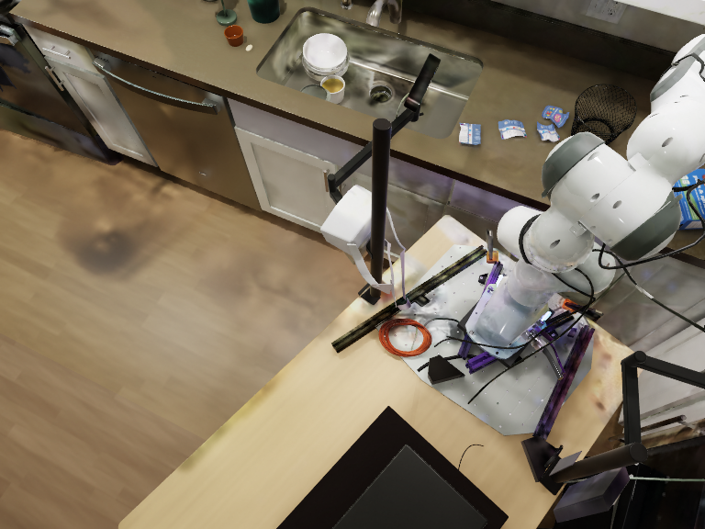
- Depth of the cabinet door near (x=102, y=77) from the viewer?
- 2.12 m
- What's the distance from my viewpoint to point (x=251, y=413)?
- 1.37 m
- Distance from camera: which is greater, point (x=369, y=519) or point (x=412, y=54)?
- point (x=412, y=54)
- Please report the distance between the lens and the black wire mesh basket near (x=586, y=119).
- 1.69 m
- Is point (x=704, y=400) more remote from the camera than point (x=262, y=46)? (yes/no)
- no
